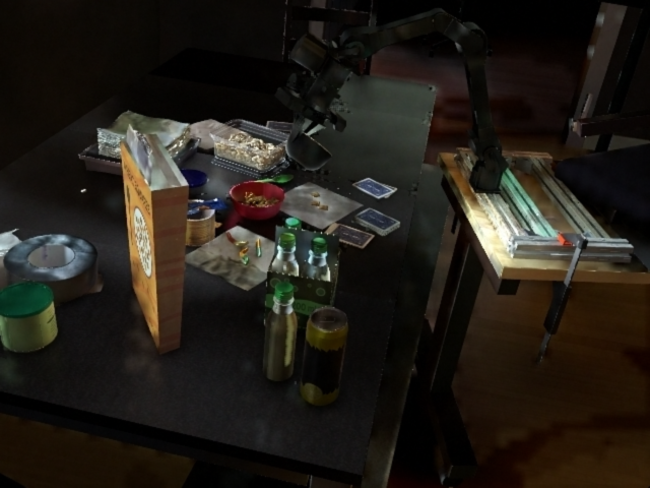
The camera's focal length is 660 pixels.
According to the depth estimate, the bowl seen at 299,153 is one hundred forty-eight centimetres from the camera.
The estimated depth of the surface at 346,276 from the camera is one hundred twenty-nine centimetres.
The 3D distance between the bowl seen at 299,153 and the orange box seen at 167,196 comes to sixty centimetres.
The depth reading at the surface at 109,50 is three hundred six centimetres.
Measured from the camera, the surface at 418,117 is two hundred nine centimetres away.
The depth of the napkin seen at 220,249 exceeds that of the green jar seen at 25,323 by thirty-three centimetres.
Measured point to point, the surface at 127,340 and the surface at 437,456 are one hundred twelve centimetres apart.
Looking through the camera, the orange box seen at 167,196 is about ninety-two centimetres away.
